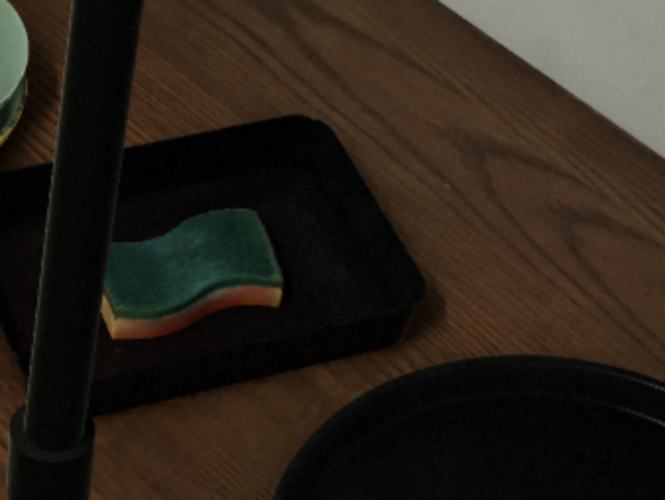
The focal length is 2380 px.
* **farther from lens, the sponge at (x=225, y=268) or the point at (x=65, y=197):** the sponge at (x=225, y=268)
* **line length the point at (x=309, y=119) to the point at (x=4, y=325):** 0.9 ft
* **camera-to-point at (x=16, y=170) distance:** 5.0 ft
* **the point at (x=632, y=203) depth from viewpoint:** 5.4 ft
